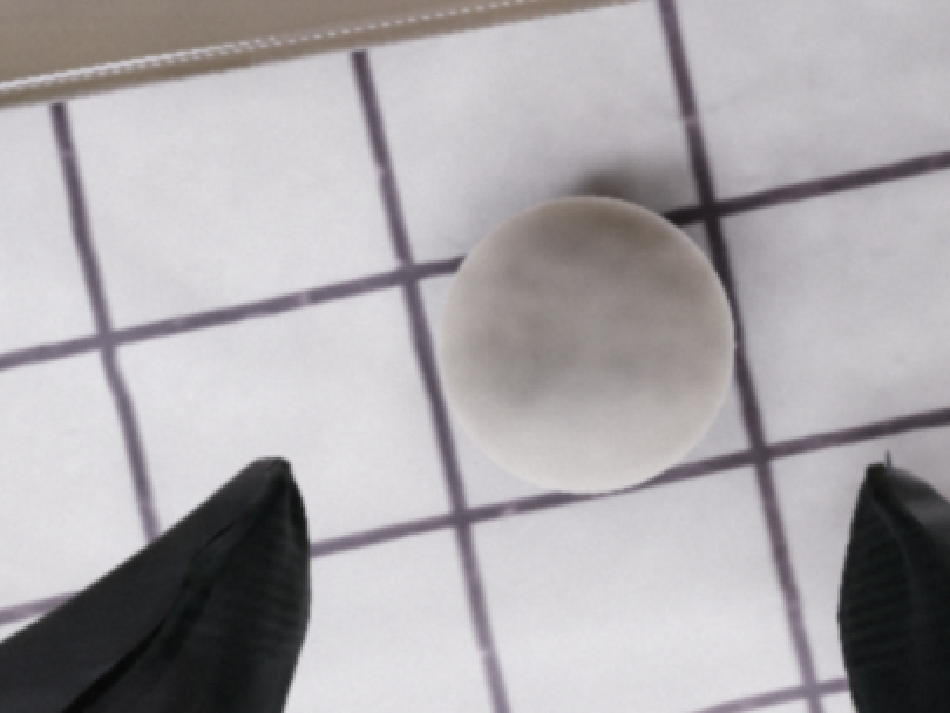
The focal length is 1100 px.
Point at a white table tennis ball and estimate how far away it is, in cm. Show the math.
Location: (615, 385)
Endpoints: (439, 344), (734, 344)
Size in the image = 734 - 439 = 295 px
Real size ~ 3.8 cm
Distance from the camera = focal length * real size / size in the image = 1100 * 3.8 / 295 = 14.2 cm
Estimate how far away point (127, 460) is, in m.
0.172
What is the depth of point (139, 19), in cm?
8.1
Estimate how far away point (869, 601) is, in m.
0.115
